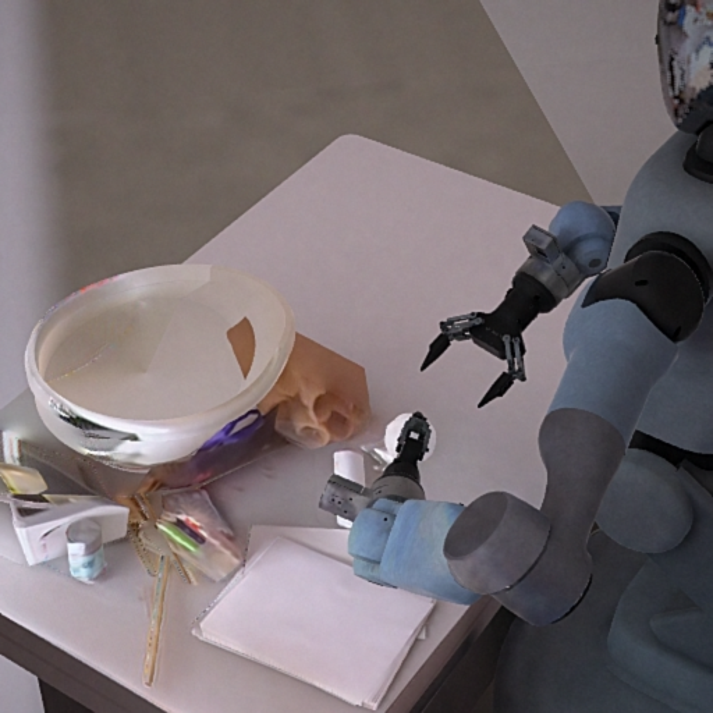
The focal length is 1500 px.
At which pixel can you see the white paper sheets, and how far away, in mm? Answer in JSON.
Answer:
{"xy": [314, 639], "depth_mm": 1897}

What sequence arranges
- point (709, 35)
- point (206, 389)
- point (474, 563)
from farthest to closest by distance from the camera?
point (206, 389)
point (709, 35)
point (474, 563)

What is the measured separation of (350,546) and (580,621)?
580mm

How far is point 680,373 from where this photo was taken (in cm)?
177.4

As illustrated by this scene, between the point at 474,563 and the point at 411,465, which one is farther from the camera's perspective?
the point at 411,465

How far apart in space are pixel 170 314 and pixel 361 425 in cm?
36.2

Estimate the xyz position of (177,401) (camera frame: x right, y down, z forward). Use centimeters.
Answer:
(-26.0, 6.6, 217.3)

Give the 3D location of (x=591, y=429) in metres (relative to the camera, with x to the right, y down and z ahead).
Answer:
(0.228, 0.071, 1.455)

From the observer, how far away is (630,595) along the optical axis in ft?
6.93

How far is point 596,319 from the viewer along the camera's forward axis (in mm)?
1548

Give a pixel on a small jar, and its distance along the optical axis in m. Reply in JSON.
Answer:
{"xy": [81, 531], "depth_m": 1.954}

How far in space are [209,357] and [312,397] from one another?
0.18 metres

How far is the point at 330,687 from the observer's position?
72.50 inches

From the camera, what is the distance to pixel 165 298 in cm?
236.3

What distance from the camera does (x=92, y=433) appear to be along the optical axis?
1985 millimetres

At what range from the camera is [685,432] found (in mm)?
1834

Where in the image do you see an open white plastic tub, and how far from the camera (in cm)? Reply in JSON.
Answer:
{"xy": [128, 359], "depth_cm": 224.6}

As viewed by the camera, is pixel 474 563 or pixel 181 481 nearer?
pixel 474 563

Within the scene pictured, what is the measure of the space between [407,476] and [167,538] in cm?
38.3

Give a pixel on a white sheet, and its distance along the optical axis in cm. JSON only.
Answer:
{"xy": [318, 538], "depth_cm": 204.2}

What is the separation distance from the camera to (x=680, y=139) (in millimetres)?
1717
